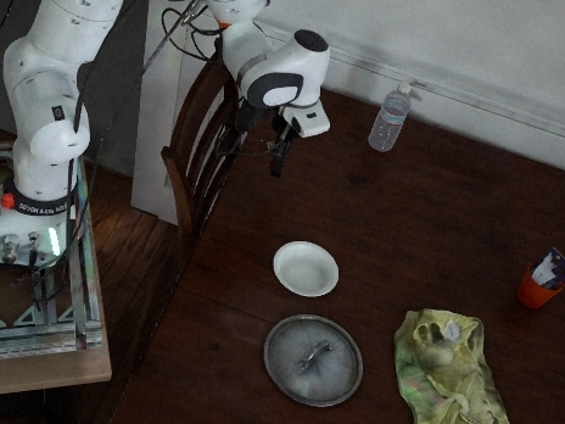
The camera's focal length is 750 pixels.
Query: Could a parallel gripper set to 0.035 meters close around the blue white wrapper located at (550,278)?
Result: no
Query: Teleop here, how wide is the silver pot lid located at (328,351) so I can set the jaws?
Result: roughly 0.2 meters
Query: Which is the more distant of the blue white wrapper located at (550,278) and the clear water bottle located at (381,140)?
Result: That would be the clear water bottle.
Query: In this image, is the white bowl located at (291,262) narrower than 0.3 meters?
Result: yes
